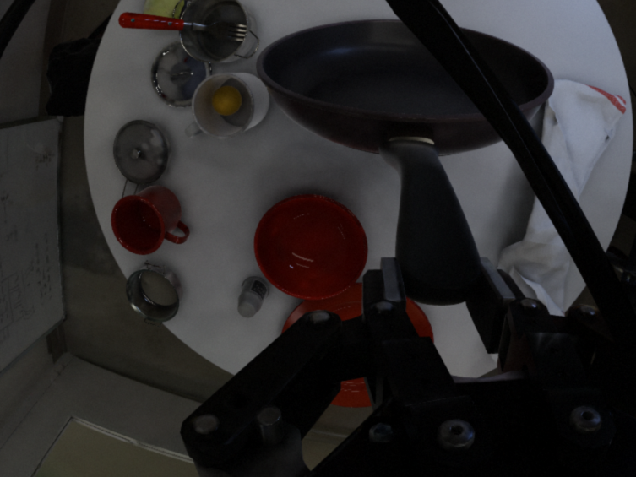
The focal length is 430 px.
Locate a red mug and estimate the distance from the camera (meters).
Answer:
(133,213), 0.646 meters

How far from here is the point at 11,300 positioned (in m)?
1.287

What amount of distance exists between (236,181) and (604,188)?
23.17 inches

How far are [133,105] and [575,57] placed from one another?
679 millimetres

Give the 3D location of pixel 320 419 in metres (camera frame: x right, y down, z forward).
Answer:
(0.002, 0.794, 1.778)

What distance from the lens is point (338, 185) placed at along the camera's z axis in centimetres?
62.5

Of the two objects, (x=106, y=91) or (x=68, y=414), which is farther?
(x=68, y=414)

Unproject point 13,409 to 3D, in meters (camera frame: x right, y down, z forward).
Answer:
(-1.251, 0.710, 1.366)

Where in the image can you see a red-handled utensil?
(221, 34)

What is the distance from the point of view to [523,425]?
0.077 meters

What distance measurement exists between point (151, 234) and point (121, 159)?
12.8 cm

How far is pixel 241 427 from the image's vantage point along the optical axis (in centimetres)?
8.0

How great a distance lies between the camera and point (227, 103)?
1.781 feet

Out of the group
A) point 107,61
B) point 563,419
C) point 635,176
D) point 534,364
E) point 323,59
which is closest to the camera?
point 563,419

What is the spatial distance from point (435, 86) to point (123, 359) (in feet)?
5.858

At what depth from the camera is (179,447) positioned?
1505mm

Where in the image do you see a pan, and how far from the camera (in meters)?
(328, 70), 0.519 meters

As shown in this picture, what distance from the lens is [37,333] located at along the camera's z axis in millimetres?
1479

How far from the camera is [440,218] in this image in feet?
0.559

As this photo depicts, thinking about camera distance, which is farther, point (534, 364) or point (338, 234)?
point (338, 234)

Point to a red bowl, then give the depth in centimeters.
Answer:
(317,251), 66.1 centimeters
